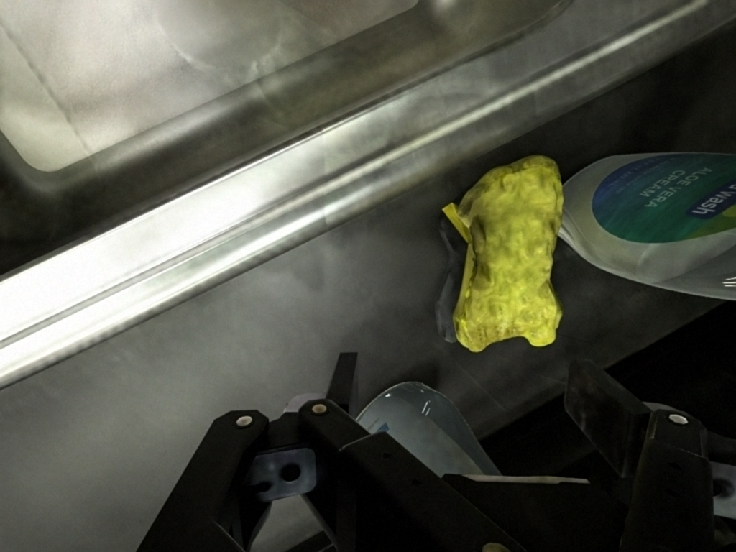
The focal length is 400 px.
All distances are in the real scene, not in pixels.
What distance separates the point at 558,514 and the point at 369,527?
0.04 meters

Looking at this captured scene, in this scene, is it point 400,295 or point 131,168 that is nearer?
point 400,295

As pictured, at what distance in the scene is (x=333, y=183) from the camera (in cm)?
18.8

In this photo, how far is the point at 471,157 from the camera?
20.3cm

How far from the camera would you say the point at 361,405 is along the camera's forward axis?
242 mm

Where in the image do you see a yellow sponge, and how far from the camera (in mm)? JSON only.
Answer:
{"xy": [476, 287], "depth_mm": 208}

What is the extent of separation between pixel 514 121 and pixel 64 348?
236 millimetres

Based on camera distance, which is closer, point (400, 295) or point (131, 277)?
point (131, 277)

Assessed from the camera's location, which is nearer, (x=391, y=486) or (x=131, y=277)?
(x=391, y=486)

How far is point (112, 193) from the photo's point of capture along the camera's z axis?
0.27 metres

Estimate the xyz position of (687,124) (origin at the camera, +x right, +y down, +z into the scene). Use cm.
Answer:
(18.4, -8.7, 23.2)

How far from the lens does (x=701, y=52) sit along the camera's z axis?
218 millimetres

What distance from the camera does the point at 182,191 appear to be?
0.17m

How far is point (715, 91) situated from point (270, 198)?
256 millimetres

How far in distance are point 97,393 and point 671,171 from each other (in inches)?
11.42

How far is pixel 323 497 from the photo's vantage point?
10.7 cm

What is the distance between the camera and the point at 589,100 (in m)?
0.21

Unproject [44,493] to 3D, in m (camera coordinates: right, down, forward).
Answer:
(-0.168, 0.113, 0.210)
